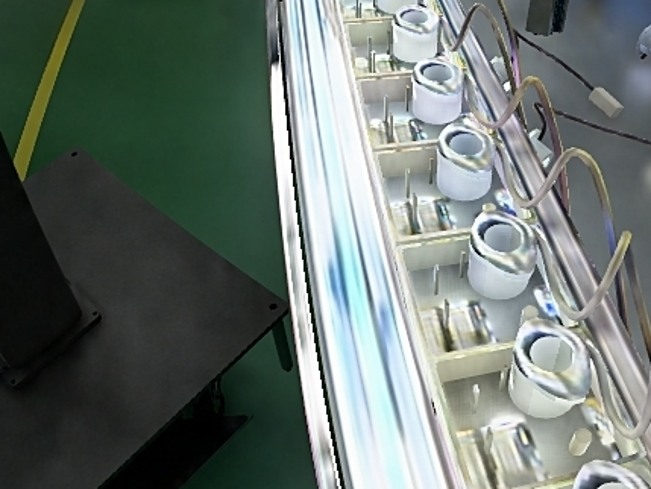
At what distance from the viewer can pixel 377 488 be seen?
0.661ft

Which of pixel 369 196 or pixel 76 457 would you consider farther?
pixel 76 457

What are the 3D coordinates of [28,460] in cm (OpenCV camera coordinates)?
(-40.0, 28.9, 86.3)

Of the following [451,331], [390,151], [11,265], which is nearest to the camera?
[451,331]

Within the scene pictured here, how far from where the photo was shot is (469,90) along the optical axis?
11.60 inches

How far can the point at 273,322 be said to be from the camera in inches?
39.16

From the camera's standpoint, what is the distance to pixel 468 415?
21.2cm

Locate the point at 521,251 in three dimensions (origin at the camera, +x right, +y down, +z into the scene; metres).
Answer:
(0.065, 0.003, 0.229)

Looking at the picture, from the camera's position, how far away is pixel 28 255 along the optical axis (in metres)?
0.872

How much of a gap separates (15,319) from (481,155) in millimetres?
813

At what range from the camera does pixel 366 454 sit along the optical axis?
0.209 metres

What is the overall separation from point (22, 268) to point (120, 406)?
217 mm

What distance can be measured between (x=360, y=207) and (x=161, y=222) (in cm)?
90.3

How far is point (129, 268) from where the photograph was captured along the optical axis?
1076 mm

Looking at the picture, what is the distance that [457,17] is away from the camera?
375 millimetres

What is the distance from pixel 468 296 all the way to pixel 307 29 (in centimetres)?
19.6

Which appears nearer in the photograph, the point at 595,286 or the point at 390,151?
the point at 595,286
